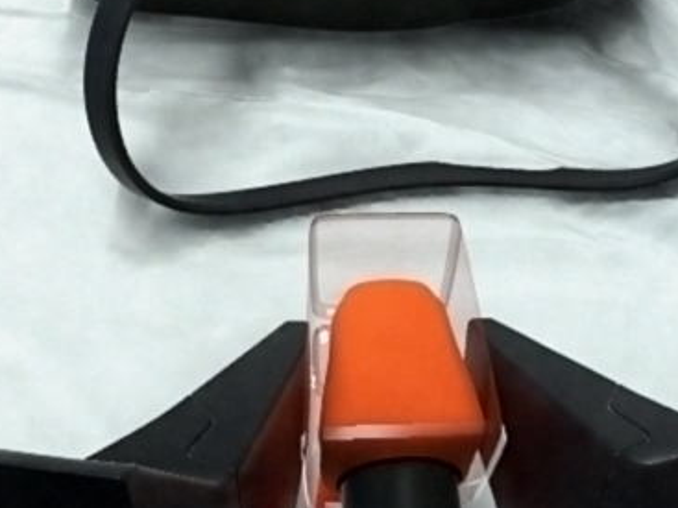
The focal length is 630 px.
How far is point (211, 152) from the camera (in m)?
0.226
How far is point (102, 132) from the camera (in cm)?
16.7
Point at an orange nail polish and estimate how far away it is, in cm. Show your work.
Pixel: (411, 326)
Endpoints: (304, 362), (491, 362)
Size in the image = 491 − 304 = 187 px
True size ≈ 2.6 cm
Depth = focal length × true size ÷ size in the image = 630 × 2.6 ÷ 187 = 8.8 cm
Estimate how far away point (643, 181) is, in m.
0.185
